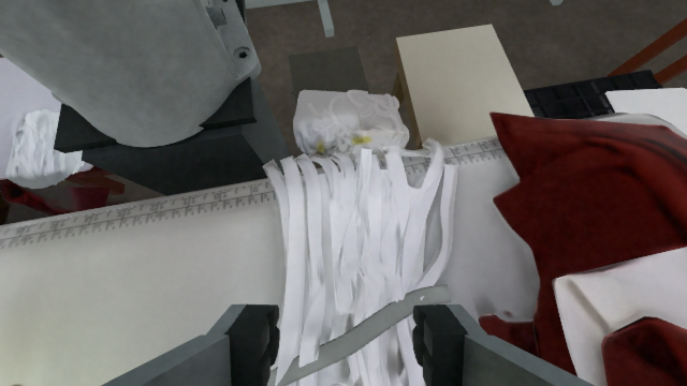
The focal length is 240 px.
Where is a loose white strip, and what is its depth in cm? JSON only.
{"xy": [366, 163], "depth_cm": 19.1}
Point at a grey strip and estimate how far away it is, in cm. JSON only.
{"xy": [438, 292], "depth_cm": 17.0}
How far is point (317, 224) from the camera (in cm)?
17.5
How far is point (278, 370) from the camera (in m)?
0.151
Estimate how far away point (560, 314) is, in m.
0.119
